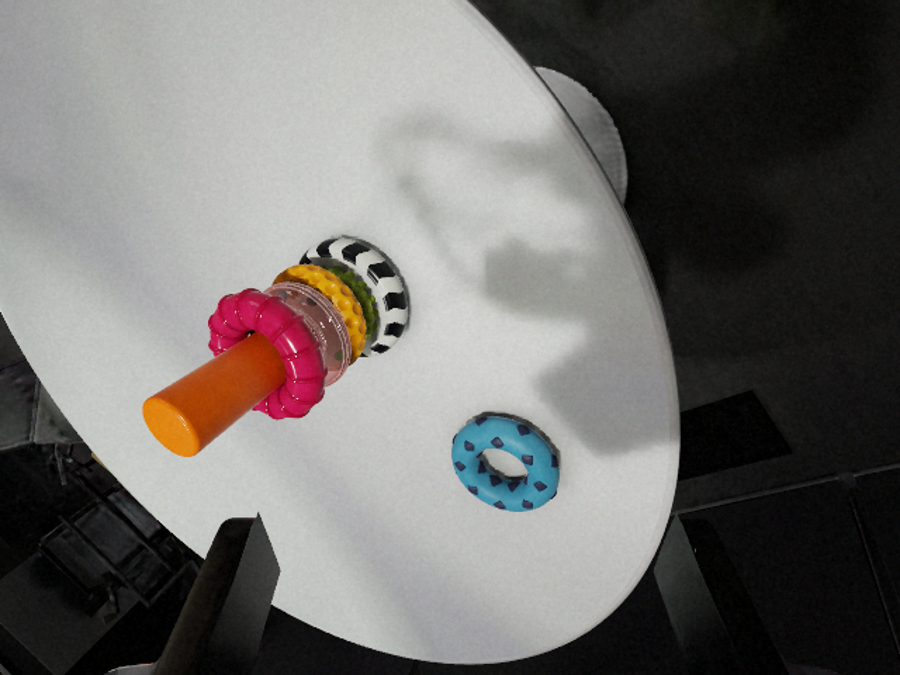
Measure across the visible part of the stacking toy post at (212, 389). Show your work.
Real size ≈ 3.9 cm
Opposite edges: (199, 367), (233, 423)
Size in pixels = √((233 - 199)² + (423 - 367)²) = 66 px
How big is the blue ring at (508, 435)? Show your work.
Real size ≈ 9.4 cm
Opposite edges: (466, 424), (545, 504)
Size in pixels = √((545 - 466)² + (504 - 424)²) = 112 px
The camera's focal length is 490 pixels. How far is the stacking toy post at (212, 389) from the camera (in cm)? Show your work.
Distance from the camera = focal length × real size / size in pixels = 490 × 3.9 / 66 = 29.0 cm
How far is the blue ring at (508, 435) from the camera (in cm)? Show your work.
Distance from the camera = focal length × real size / size in pixels = 490 × 9.4 / 112 = 41.1 cm
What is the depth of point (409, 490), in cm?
52.2
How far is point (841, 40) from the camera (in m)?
1.007
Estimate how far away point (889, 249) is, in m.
1.133
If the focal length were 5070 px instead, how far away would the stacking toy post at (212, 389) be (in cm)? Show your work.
Distance from the camera = focal length × real size / size in pixels = 5070 × 3.9 / 66 = 299.6 cm
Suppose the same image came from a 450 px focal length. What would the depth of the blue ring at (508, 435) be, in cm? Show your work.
Distance from the camera = focal length × real size / size in pixels = 450 × 9.4 / 112 = 37.8 cm
